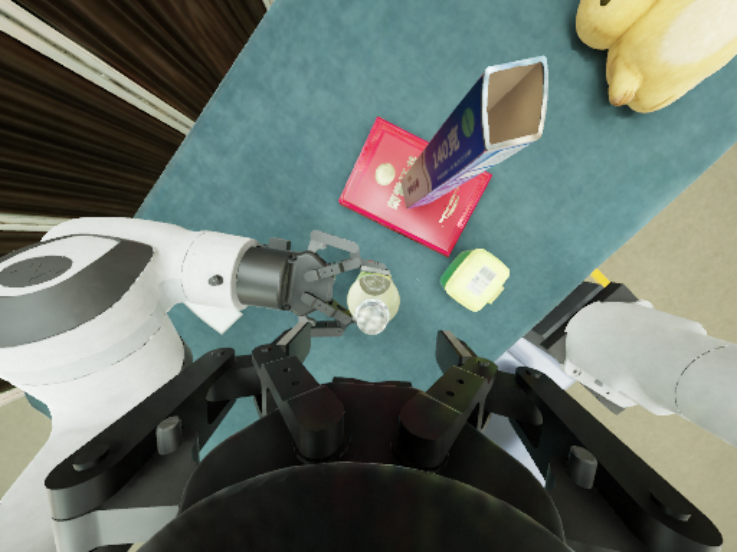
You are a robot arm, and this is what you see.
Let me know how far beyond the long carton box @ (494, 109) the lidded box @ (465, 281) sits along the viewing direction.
0.143 m
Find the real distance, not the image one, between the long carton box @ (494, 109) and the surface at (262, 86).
0.377 m
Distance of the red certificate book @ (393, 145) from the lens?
0.357 m
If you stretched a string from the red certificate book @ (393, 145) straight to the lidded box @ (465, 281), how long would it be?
0.252 m
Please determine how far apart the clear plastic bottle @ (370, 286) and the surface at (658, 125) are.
0.555 m
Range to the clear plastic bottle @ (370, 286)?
0.227 m
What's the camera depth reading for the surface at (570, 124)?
0.355 m
